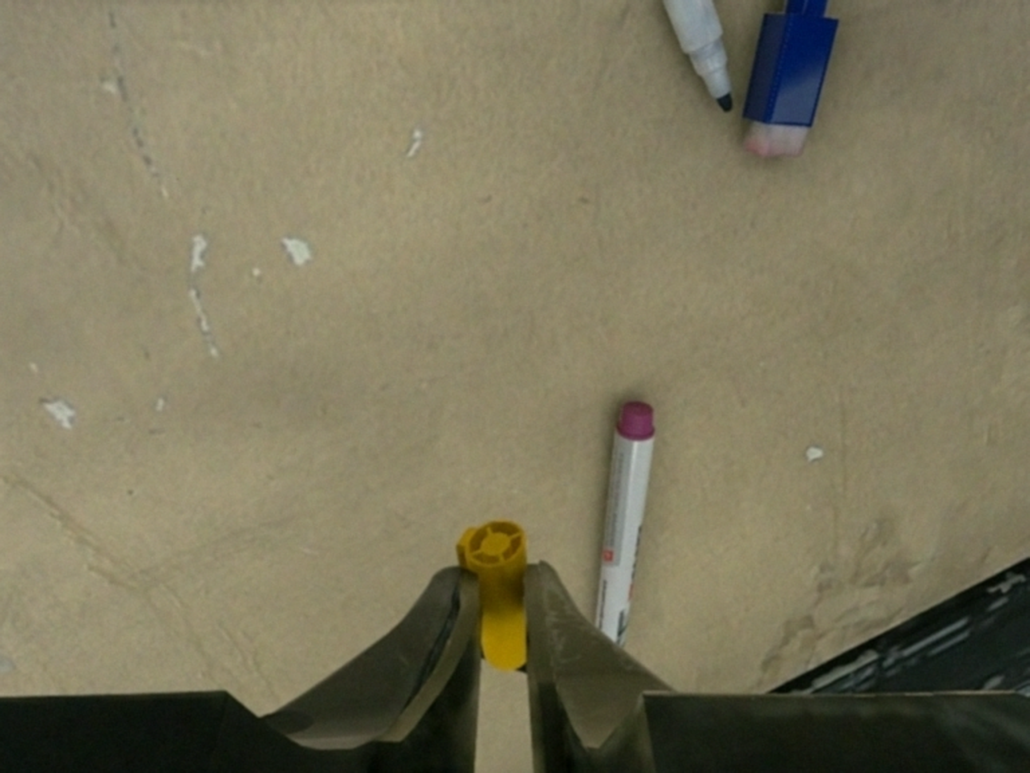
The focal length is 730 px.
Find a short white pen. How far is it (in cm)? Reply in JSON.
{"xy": [696, 15], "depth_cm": 15.6}
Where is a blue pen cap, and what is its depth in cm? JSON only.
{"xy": [769, 101], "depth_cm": 16.5}
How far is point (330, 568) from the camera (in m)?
0.215
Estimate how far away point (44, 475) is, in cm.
18.5
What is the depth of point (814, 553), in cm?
25.0
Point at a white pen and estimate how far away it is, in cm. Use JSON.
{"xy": [617, 593], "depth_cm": 22.7}
